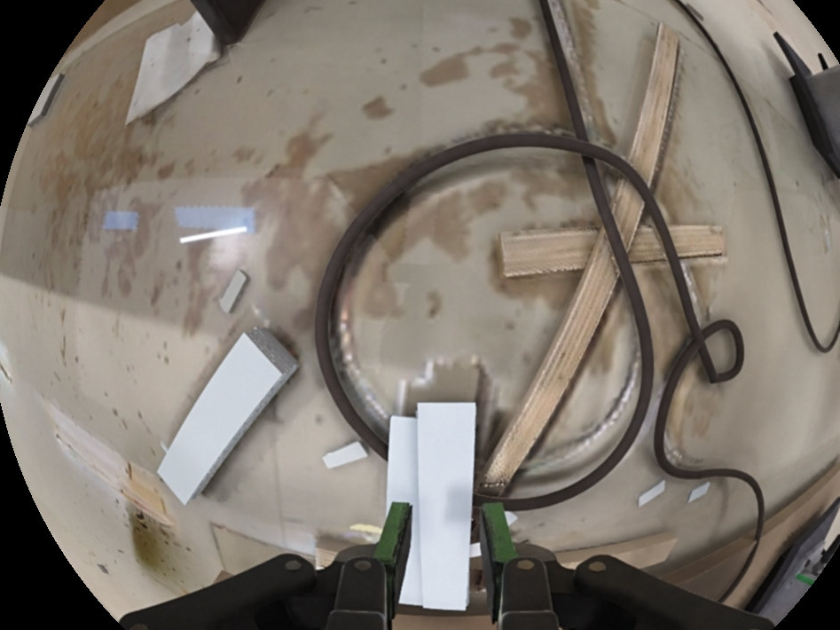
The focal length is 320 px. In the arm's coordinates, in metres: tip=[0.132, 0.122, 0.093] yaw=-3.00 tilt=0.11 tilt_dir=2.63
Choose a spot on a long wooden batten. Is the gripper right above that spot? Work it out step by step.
Long wooden batten: pixel (507, 450)
Where the gripper would land: (440, 492)
Gap right in the image ≈ 0.035 m
Gap up in the image ≈ 0.016 m
Image right, in the arm's axes = (cos(yaw), sin(yaw)) = (cos(-3.00), sin(-3.00)) = (-0.990, -0.141)
Image up, in the arm's axes = (-sin(yaw), cos(yaw)) = (0.141, -0.990)
Move = gap right × image right + gap up × image up = 0.035 × (-0.990, -0.141) + 0.016 × (0.141, -0.990) = (-0.032, -0.021) m
New position = tip + move = (0.132, 0.122) + (-0.032, -0.021) = (0.100, 0.101) m
Length of the move = √((-0.032)² + (-0.021)²) = 0.038 m
Lined up (within 0.02 m)? 0.038 ≥ 0.02, so no
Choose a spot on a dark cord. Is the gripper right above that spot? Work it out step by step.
Dark cord: pixel (321, 305)
Where the gripper would land: (440, 492)
Gap right in the image ≈ -0.055 m
Gap up in the image ≈ 0.090 m
Image right, in the arm's axes = (cos(yaw), sin(yaw)) = (cos(-3.00), sin(-3.00)) = (-0.990, -0.141)
Image up, in the arm's axes = (-sin(yaw), cos(yaw)) = (0.141, -0.990)
Move = gap right × image right + gap up × image up = -0.055 × (-0.990, -0.141) + 0.090 × (0.141, -0.990) = (0.067, -0.081) m
New position = tip + move = (0.132, 0.122) + (0.067, -0.081) = (0.199, 0.041) m
Length of the move = √(0.067² + (-0.081)²) = 0.105 m
Lined up (within 0.02 m)? 0.105 ≥ 0.02, so no
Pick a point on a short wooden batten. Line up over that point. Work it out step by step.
Short wooden batten: pixel (554, 244)
Where the gripper would land: (440, 492)
Gap right in the image ≈ 0.059 m
Gap up in the image ≈ 0.120 m
Image right, in the arm's axes = (cos(yaw), sin(yaw)) = (cos(-3.00), sin(-3.00)) = (-0.990, -0.141)
Image up, in the arm's axes = (-sin(yaw), cos(yaw)) = (0.141, -0.990)
Move = gap right × image right + gap up × image up = 0.059 × (-0.990, -0.141) + 0.120 × (0.141, -0.990) = (-0.041, -0.127) m
New position = tip + move = (0.132, 0.122) + (-0.041, -0.127) = (0.091, -0.005) m
Length of the move = √((-0.041)² + (-0.127)²) = 0.133 m
Lined up already (within 0.02 m)? 0.133 ≥ 0.02, so no
